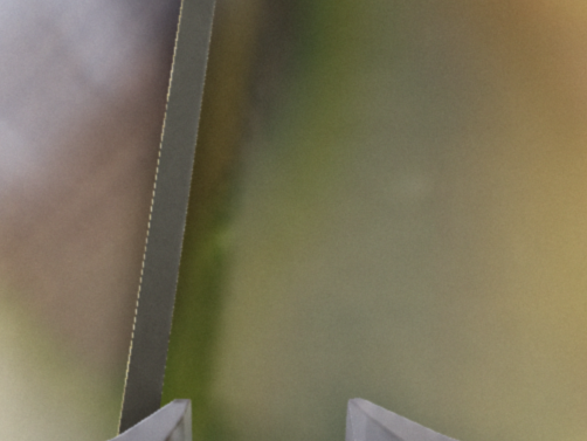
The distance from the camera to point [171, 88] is 13 centimetres.
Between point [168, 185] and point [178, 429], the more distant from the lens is point [168, 185].
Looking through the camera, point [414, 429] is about 9 centimetres away.
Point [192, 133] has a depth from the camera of 13 centimetres.
